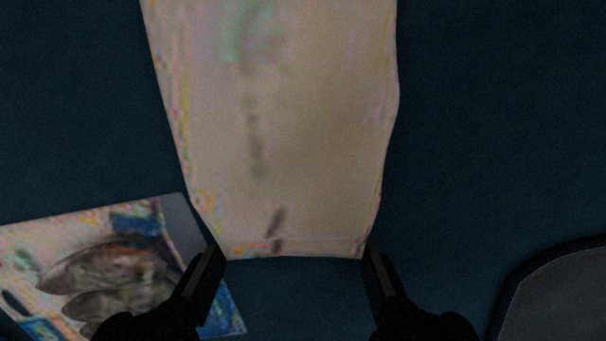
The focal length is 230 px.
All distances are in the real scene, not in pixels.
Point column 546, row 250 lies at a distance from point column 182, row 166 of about 22.0 centimetres.
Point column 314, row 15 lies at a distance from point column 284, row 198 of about 7.1 centimetres.
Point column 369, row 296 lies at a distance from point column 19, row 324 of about 26.3 centimetres.
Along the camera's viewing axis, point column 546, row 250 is 14.2 centimetres out.
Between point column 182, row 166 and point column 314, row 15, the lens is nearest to point column 314, row 15.
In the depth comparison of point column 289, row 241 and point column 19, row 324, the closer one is point column 289, row 241.
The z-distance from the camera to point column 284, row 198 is 10.4 centimetres.
